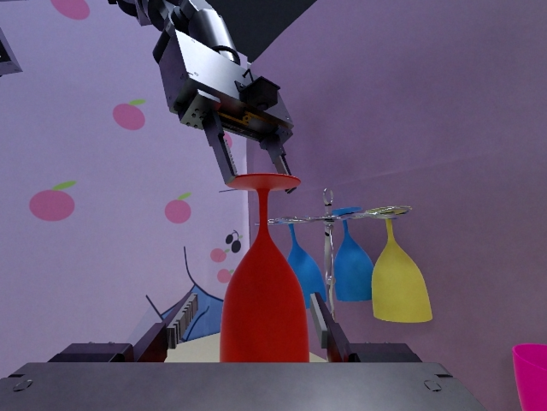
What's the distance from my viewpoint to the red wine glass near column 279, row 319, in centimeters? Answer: 20.3
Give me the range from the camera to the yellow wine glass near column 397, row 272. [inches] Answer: 15.0
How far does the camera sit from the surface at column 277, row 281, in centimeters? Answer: 21.5
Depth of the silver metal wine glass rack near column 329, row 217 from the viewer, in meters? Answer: 0.406
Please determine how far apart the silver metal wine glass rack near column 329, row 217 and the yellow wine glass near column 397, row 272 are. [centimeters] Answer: 12.7
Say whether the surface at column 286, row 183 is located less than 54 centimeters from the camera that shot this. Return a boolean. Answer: true
